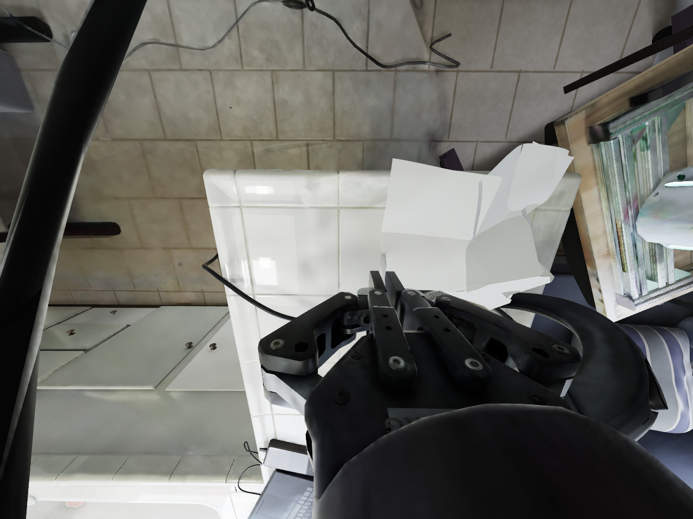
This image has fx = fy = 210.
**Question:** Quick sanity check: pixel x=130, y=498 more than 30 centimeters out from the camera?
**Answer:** yep

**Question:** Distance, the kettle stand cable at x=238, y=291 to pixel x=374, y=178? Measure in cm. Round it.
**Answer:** about 28 centimeters

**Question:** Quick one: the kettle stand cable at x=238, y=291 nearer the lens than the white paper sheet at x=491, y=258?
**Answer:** nope

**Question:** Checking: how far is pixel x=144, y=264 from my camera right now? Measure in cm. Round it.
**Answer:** about 135 centimeters

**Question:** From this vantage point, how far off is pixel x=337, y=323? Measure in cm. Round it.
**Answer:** about 12 centimeters

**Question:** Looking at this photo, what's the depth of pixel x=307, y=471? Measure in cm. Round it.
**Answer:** about 51 centimeters

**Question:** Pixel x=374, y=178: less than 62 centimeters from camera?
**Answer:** yep

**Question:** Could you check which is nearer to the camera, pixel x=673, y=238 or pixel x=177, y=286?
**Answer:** pixel x=673, y=238

